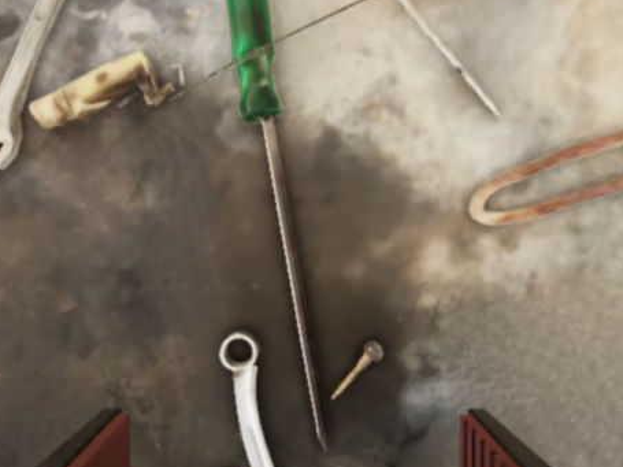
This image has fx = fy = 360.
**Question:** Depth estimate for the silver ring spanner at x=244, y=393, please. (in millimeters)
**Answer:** About 236 millimeters

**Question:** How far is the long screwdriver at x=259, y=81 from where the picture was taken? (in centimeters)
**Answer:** About 22.8 centimeters

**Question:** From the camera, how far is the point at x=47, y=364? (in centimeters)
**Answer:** About 24.3 centimeters

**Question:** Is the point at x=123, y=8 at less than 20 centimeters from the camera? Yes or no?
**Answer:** No

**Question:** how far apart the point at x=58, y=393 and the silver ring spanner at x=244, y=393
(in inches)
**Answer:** About 5.2 inches

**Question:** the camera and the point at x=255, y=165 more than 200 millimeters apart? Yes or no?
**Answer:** Yes

